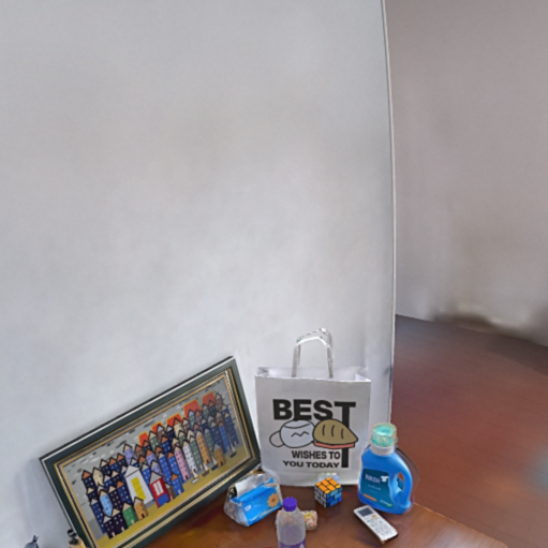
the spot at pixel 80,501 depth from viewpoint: 4 ft
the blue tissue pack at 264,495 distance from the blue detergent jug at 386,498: 1 ft
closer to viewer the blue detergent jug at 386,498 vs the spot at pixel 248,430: The blue detergent jug at 386,498
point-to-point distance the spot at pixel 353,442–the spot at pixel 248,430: 1 ft
